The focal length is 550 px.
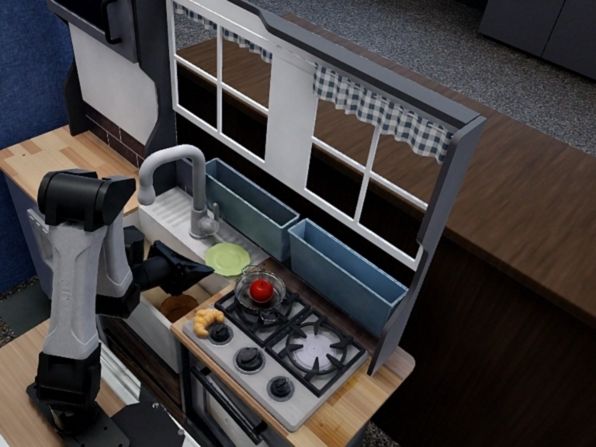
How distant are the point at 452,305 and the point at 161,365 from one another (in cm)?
66.6

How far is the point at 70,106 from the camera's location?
4.590ft

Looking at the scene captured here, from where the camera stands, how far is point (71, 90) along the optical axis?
1.376 metres

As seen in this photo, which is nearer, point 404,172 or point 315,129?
point 404,172

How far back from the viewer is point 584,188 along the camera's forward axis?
44.22 inches

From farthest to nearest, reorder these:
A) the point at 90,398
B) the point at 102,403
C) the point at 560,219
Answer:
the point at 560,219 → the point at 102,403 → the point at 90,398

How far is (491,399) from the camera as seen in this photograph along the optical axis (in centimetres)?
114.5

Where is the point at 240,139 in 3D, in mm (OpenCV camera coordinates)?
(-140, -204, 1329)

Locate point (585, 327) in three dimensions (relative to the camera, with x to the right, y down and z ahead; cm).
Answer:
(47.7, 17.2, 91.0)

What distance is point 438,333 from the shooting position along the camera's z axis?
3.821ft

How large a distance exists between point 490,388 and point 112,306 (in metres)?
0.766

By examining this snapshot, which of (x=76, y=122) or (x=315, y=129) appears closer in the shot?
(x=315, y=129)

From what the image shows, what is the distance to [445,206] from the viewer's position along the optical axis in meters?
0.777

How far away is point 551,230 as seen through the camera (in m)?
1.015

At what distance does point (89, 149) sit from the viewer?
1422 millimetres

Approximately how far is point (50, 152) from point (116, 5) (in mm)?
523

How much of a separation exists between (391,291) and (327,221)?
0.313 metres
